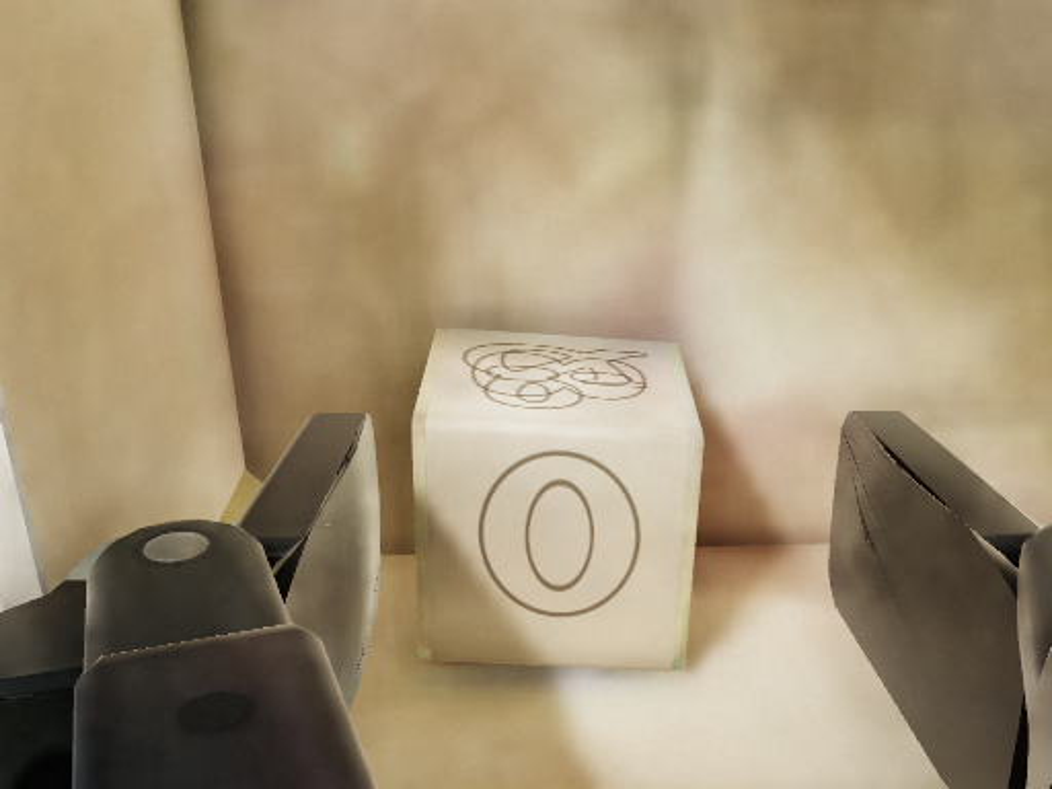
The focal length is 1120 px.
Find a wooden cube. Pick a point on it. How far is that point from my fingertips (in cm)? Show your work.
Where the fingertips would meet: pixel (600, 496), depth: about 12.6 cm
Wooden cube: pixel (512, 568), depth: about 12.1 cm
Ahead = object depth - fingertip depth = 12.1 - 12.6 = -0.5 cm
Right of the fingertips: about -1.0 cm
Down from the fingertips: about 0.7 cm
Distance = sqrt(ahead^2 + right^2 + down^2) = sqrt((-0.5)^2 + (-1.0)^2 + 0.7^2) = 1.3 cm
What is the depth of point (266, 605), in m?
0.07
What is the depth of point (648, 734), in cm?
11.9
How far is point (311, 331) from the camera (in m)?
0.14
